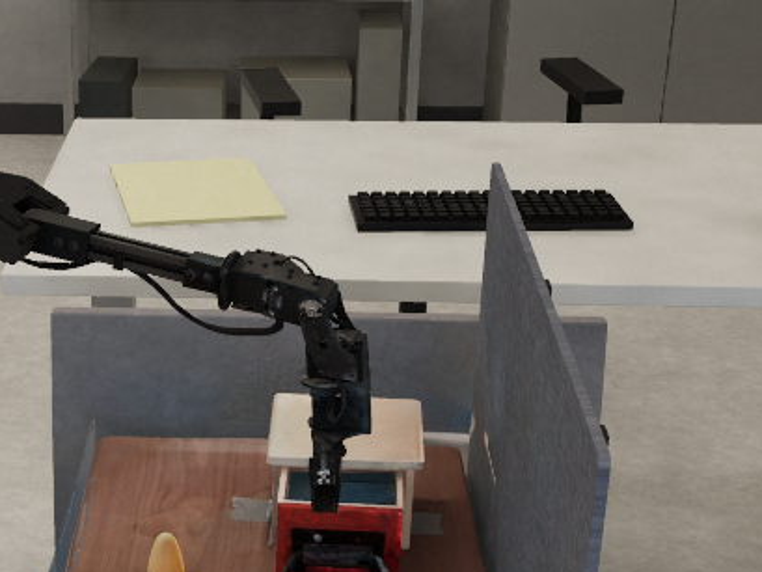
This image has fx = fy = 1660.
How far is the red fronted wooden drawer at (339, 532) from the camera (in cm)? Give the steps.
Real size ≈ 11.1 cm
Opposite edges: (275, 530), (402, 534)
Size in pixels = √((402 - 275)² + (534 - 530)²) = 127 px
Depth = focal length × real size / size in pixels = 1660 × 11.1 / 127 = 145.1 cm
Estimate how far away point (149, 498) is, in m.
1.671
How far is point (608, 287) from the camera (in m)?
1.997
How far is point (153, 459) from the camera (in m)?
1.751
